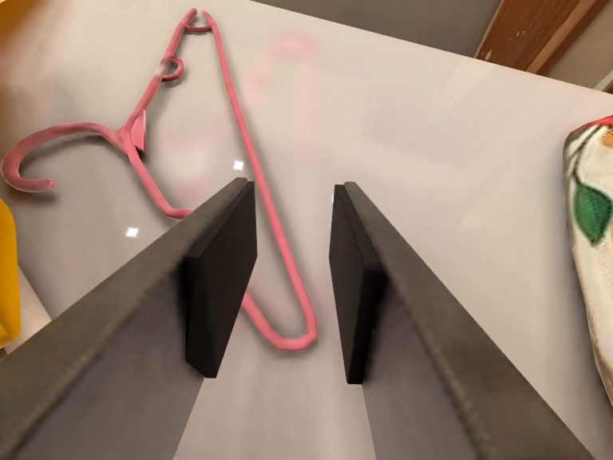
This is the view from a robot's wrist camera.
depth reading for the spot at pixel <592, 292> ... 4.6in.
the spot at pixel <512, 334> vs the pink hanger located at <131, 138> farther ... The pink hanger located at <131, 138>.
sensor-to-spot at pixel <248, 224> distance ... 3.2in.
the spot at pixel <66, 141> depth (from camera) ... 6.5in.
